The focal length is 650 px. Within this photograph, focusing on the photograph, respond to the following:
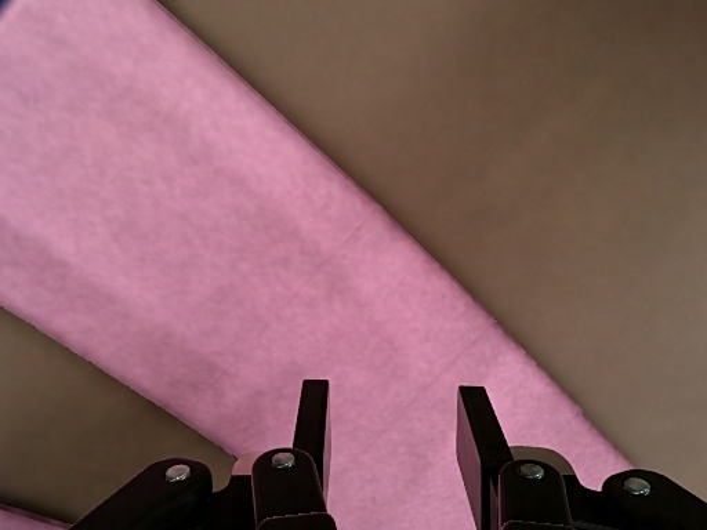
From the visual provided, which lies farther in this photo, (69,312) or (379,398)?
(379,398)

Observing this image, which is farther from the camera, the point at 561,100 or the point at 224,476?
the point at 224,476

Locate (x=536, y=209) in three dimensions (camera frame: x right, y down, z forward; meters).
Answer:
(0.080, -0.024, 0.283)

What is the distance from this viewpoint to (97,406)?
0.259 meters

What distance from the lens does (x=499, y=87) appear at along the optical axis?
25.4 centimetres

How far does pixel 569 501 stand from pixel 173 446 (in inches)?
7.72

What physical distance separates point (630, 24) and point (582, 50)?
2.3 cm

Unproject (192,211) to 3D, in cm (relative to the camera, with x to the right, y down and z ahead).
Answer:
(-5.8, -1.9, 23.3)

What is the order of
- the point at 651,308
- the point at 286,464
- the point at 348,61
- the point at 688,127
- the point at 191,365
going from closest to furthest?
the point at 286,464, the point at 348,61, the point at 191,365, the point at 688,127, the point at 651,308

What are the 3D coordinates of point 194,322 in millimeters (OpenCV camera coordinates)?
(-62, 22, 251)

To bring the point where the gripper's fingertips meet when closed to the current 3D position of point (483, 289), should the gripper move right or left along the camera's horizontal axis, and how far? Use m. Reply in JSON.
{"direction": "right", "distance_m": 0.049}

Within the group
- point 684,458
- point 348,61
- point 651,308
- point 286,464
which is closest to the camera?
point 286,464

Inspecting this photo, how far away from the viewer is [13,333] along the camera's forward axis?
237mm

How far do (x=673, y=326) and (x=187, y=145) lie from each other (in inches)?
10.34

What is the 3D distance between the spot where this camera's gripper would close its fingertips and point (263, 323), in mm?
102

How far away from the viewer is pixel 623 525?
0.374ft

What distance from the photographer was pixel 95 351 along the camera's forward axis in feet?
0.799

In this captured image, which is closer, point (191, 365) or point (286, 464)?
point (286, 464)

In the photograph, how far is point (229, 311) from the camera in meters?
0.253

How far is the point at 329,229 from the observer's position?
0.252m

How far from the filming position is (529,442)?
335 mm

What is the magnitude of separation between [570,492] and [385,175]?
0.154 meters

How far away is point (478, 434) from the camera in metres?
0.143

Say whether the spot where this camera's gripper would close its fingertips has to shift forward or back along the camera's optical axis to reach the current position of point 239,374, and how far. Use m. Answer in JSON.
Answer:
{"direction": "forward", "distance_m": 0.095}

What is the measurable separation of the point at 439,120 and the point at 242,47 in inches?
3.16

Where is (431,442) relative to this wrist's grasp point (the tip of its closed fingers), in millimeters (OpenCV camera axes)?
(28, 45, 143)

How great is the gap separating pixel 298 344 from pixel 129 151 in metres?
0.102
